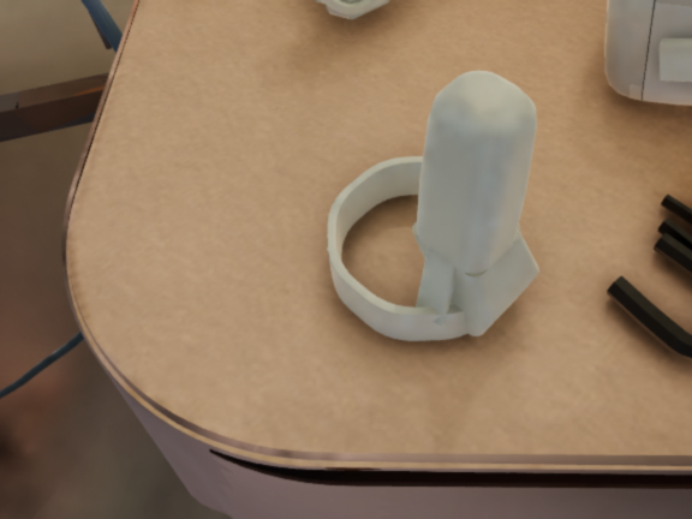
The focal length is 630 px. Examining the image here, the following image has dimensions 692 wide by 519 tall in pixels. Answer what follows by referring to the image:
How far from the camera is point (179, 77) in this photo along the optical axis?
1.310 feet

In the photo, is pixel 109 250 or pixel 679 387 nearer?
pixel 679 387

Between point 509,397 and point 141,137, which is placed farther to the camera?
point 141,137

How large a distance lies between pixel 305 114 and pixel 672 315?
8.89 inches

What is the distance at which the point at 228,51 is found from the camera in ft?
1.34

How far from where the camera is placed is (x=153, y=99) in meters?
0.39

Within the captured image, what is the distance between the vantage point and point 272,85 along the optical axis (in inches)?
15.33

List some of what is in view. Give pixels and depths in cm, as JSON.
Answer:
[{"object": "white vr controller", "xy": [471, 129], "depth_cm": 19.4}]

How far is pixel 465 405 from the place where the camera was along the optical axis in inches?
10.80

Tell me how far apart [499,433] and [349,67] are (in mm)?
240

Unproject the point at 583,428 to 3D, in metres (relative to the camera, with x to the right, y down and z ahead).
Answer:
(0.101, 0.072, 0.265)

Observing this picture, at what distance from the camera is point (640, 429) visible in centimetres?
26.3

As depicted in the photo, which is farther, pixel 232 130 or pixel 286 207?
pixel 232 130

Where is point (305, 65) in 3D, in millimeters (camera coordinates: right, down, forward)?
(-25, -122, 397)

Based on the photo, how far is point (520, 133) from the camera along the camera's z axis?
0.640ft

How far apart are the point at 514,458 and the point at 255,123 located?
23.5cm

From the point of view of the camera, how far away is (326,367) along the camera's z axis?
0.29 metres

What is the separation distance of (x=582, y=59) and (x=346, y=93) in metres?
0.15
